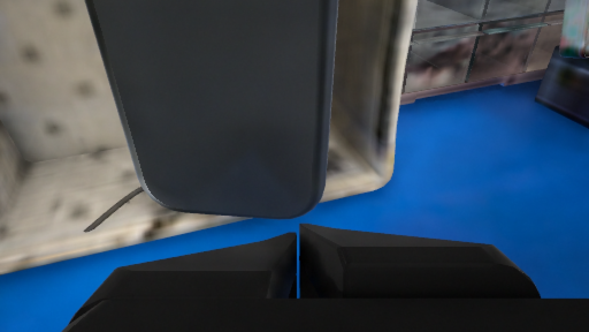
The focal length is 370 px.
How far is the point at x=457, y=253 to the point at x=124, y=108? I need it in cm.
17.1 cm
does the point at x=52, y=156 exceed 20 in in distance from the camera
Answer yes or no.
No
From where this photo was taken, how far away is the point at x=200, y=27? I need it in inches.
5.9 in
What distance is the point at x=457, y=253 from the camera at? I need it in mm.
38 mm
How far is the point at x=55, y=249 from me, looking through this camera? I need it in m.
0.196 m
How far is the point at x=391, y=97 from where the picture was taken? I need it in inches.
8.2 in
